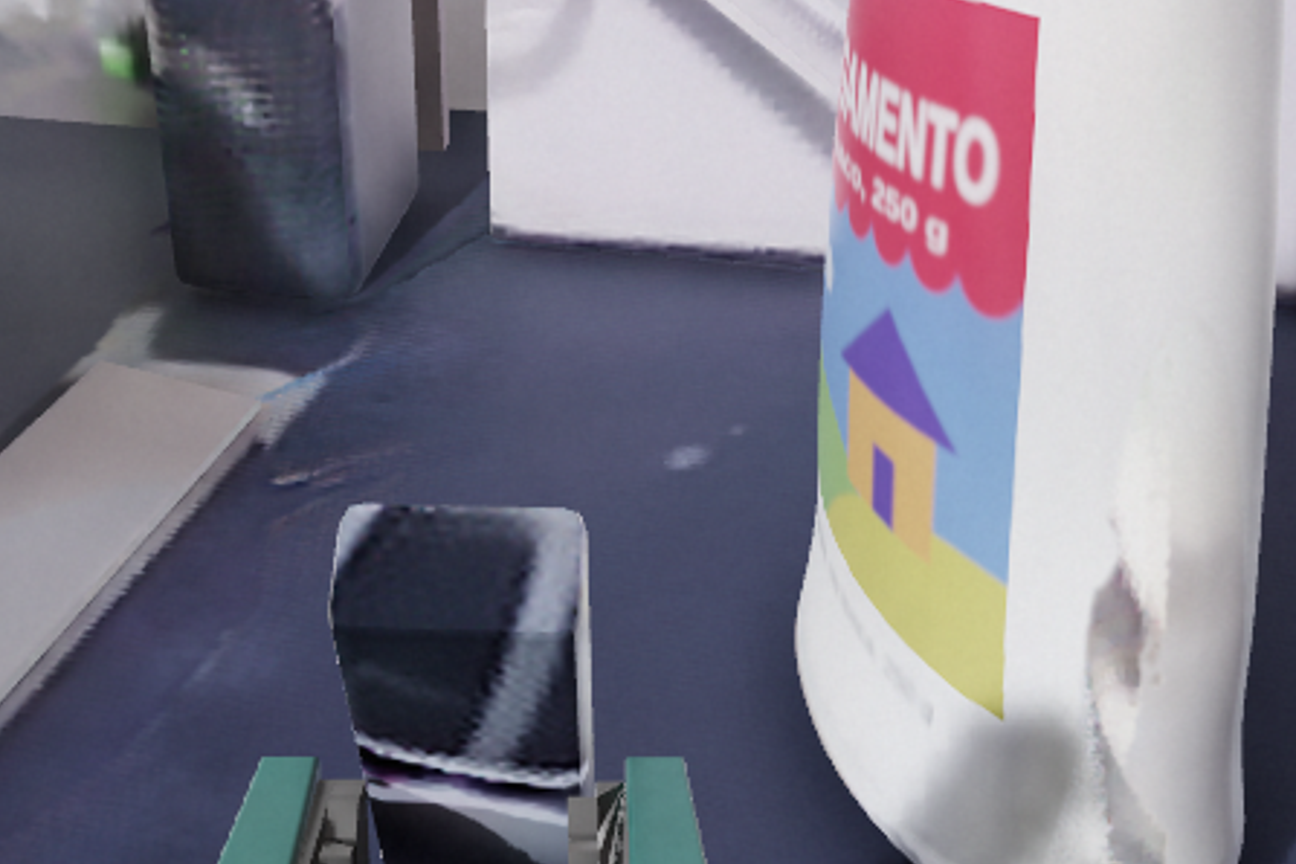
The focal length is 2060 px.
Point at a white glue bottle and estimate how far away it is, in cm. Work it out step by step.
Position in the image: (1120, 558)
Opposite edges: (823, 281), (1272, 307)
Span in the image = √((1272 - 823)² + (307 - 281)²) = 450 px
Physical span ≈ 4.8 cm
Distance from the camera = focal length × physical span / span in the image = 2060 × 4.8 / 450 = 22.0 cm
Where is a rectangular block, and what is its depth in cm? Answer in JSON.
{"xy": [265, 207], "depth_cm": 34.9}
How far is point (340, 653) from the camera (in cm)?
13.1
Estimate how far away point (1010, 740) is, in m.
0.22
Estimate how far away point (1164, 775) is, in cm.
21.3
